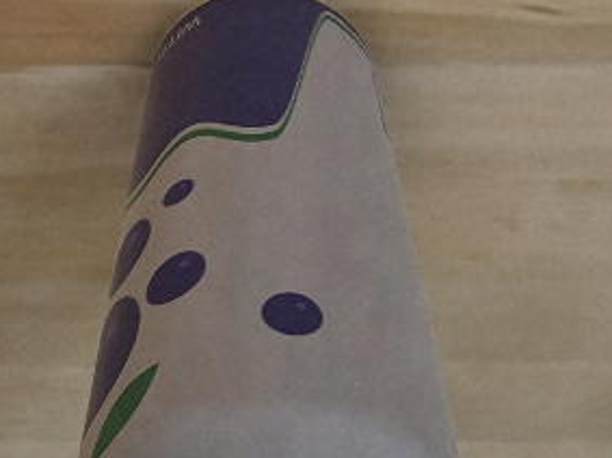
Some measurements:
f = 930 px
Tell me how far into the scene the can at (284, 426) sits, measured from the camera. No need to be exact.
10 centimetres
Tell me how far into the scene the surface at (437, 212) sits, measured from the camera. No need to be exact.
25 centimetres
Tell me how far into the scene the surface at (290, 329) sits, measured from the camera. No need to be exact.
12 centimetres
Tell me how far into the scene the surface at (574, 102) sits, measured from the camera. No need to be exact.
23 centimetres
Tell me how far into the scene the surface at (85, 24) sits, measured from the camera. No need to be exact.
21 centimetres
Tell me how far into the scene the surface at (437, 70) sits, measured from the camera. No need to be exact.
22 centimetres
